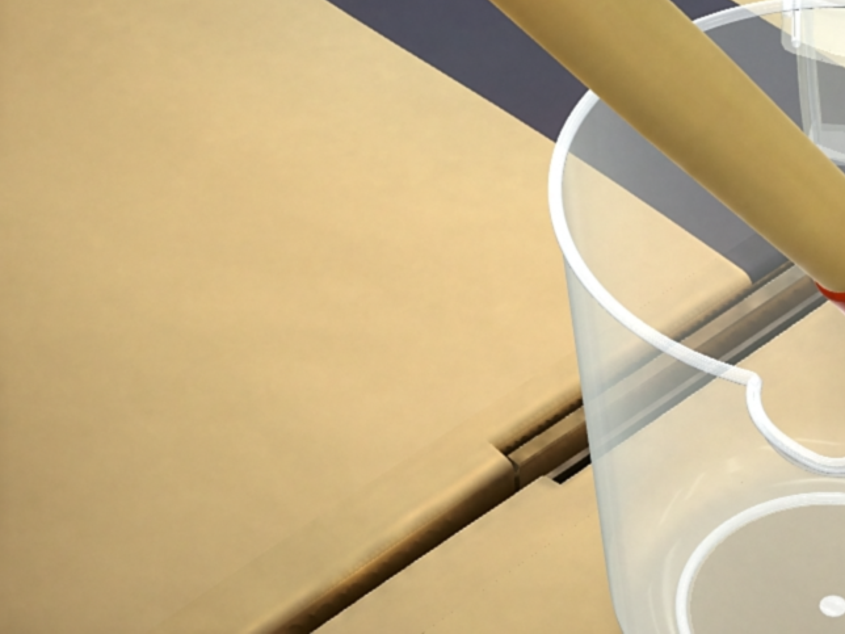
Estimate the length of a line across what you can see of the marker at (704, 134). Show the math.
Real size ~ 1.3 cm
Edges: (677, 165), (752, 81)
Apparent size = sqrt((752 - 677)**2 + (165 - 81)**2) = 113 px
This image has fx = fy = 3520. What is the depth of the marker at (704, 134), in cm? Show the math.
Depth = focal length * real size / apparent size = 3520 * 1.3 / 113 = 40.5 cm
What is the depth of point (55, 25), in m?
0.65
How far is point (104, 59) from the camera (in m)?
0.64
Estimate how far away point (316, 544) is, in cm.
54.6
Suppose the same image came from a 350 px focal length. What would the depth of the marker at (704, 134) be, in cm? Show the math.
Depth = focal length * real size / apparent size = 350 * 1.3 / 113 = 4.0 cm
